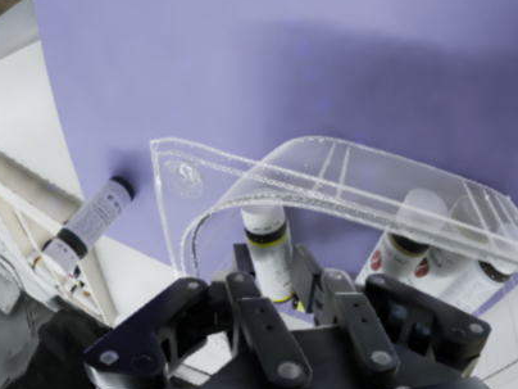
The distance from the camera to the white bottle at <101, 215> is 19.8 centimeters.
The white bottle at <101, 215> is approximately 2.3 centimeters in width.
